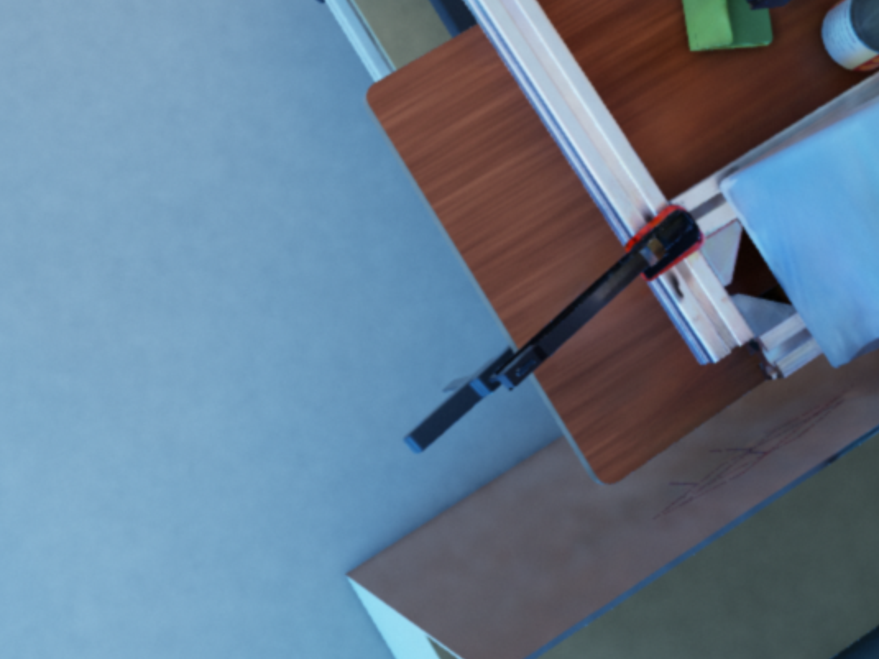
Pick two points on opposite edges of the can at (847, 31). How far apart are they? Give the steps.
Actual size ≈ 6.1 cm
Edge pixels: (832, 6), (870, 69)
Apparent size = √((870 - 832)² + (69 - 6)²) = 74 px
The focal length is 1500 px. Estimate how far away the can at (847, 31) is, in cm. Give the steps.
Depth = focal length · actual size / apparent size = 1500 · 6.1 / 74 = 123.6 cm
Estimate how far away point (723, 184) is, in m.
1.169
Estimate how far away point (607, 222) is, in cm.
120.8
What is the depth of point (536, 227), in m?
1.201
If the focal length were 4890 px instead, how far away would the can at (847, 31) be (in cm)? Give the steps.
Depth = focal length · actual size / apparent size = 4890 · 6.1 / 74 = 403.1 cm
